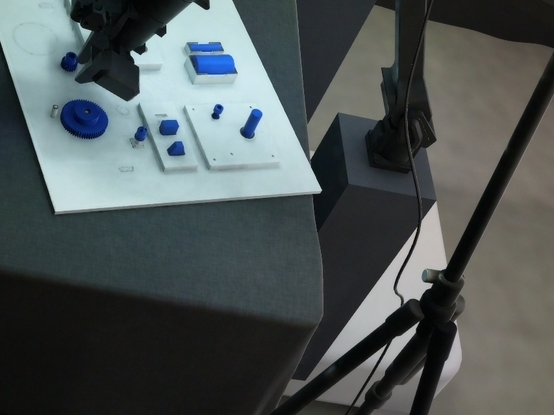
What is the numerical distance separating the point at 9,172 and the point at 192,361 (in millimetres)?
335

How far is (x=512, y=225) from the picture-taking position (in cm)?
287.2

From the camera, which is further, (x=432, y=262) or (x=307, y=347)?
(x=432, y=262)

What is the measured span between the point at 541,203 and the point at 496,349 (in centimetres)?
52.2

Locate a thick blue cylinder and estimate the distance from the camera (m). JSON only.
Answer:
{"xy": [202, 61], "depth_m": 1.655}

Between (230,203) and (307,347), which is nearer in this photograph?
(230,203)

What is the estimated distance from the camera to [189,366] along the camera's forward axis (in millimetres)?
1520

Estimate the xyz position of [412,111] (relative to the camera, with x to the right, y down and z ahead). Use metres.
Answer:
(0.185, -0.131, 1.605)

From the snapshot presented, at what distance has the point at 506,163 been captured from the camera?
1.218 meters

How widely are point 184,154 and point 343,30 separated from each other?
0.650 m

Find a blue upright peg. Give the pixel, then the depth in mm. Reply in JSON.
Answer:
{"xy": [254, 122], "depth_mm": 1604}

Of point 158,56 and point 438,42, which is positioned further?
point 438,42

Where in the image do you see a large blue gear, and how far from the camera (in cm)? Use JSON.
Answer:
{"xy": [91, 130], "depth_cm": 152.8}

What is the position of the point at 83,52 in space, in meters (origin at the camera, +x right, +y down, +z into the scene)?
(-0.256, -0.206, 1.553)

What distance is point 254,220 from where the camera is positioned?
5.098 ft

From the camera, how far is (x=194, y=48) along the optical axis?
1694 millimetres

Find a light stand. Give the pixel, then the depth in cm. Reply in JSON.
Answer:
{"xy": [441, 334], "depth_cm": 134.6}

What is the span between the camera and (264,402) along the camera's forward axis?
160.1 cm

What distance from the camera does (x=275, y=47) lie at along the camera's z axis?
5.883ft

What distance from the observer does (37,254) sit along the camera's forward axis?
139.3 cm

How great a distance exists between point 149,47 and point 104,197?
0.284 metres
